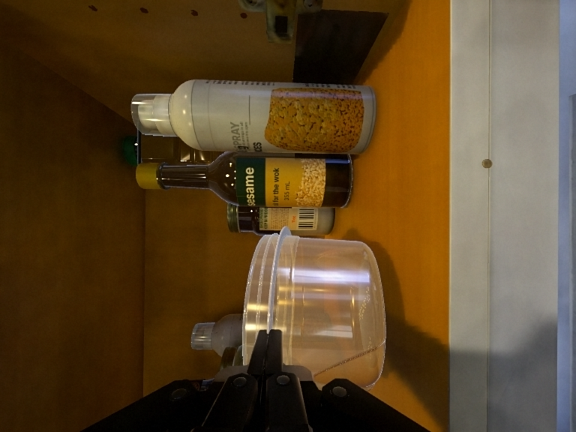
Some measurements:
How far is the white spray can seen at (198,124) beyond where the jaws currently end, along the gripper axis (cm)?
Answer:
About 6 centimeters.
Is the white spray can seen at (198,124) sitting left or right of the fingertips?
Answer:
Left.
